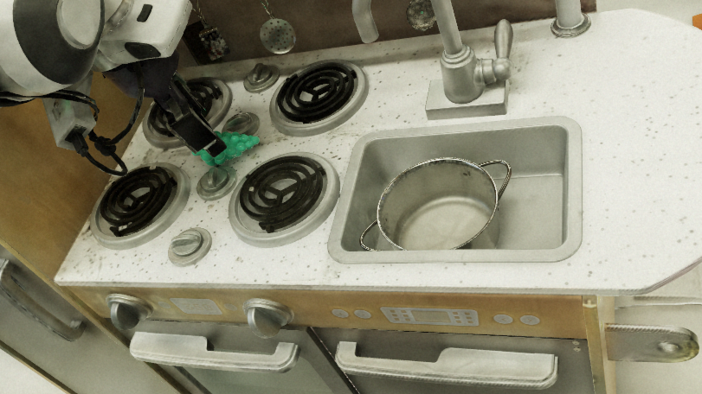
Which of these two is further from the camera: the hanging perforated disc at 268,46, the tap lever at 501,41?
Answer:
the hanging perforated disc
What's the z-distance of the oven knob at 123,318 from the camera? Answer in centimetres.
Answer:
80.6 cm
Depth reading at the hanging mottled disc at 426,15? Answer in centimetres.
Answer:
79.5 cm
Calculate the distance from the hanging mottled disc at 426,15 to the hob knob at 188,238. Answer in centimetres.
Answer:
37.6 cm
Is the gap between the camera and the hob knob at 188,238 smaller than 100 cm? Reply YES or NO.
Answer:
YES
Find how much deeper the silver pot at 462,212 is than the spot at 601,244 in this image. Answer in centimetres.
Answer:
15.8 cm
